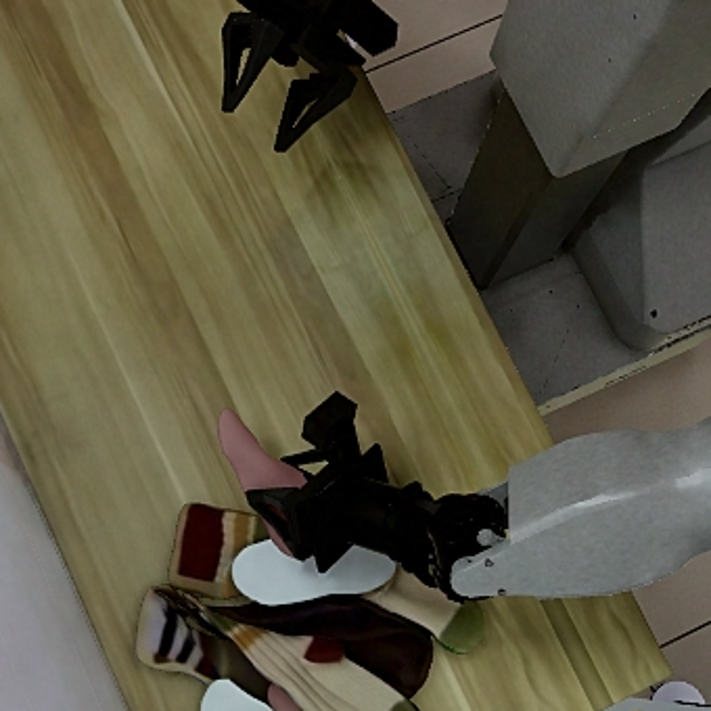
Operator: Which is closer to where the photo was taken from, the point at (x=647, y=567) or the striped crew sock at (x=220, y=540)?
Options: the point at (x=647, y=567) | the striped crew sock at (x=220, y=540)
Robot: the point at (x=647, y=567)
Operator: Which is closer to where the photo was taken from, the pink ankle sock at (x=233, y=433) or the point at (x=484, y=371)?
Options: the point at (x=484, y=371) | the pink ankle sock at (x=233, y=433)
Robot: the pink ankle sock at (x=233, y=433)
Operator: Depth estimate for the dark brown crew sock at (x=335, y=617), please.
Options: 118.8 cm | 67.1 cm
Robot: 118.8 cm
